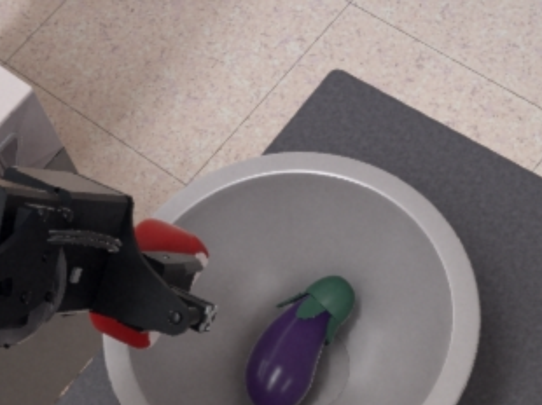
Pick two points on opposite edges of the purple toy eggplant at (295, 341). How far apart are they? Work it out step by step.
Real size ~ 2.9 cm
Endpoints: (267, 325), (319, 354)
Size in the image = sqrt((319 - 267)**2 + (354 - 325)**2) = 60 px
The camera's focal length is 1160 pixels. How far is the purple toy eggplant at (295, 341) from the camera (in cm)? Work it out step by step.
Depth = focal length * real size / size in the image = 1160 * 2.9 / 60 = 56.1 cm
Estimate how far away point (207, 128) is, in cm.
136.0
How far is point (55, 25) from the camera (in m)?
1.459
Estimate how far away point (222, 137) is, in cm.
135.1
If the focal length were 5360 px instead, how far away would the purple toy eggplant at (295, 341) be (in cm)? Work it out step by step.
Depth = focal length * real size / size in the image = 5360 * 2.9 / 60 = 259.1 cm
